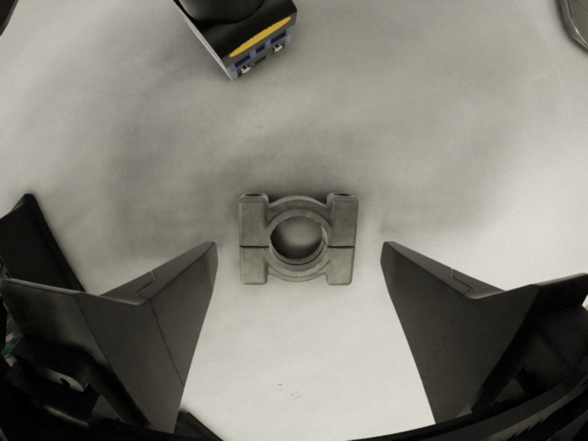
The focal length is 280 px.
The estimated depth of the grey block @ (256,254) from the camera is 11 centimeters.
Along the camera's viewing axis, the spot at pixel (394,412) is 16 centimeters out.
The depth at the spot at pixel (496,6) is 10 centimeters.
The distance separating the spot at pixel (234,47) and the grey block @ (256,254) is roughly 8 centimeters.
From the camera's viewpoint, the farther of the spot at pixel (224,225) and the spot at pixel (234,47) is the spot at pixel (224,225).
